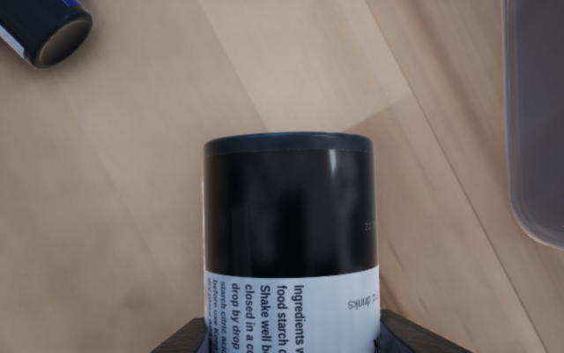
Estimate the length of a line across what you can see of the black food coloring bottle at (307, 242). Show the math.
Real size ≈ 3.3 cm
Edge pixels: (203, 244), (377, 241)
Size in the image = √((377 − 203)² + (244 − 241)²) = 174 px
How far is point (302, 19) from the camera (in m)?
0.14
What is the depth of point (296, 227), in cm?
8.4
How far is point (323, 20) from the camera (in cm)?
14.5
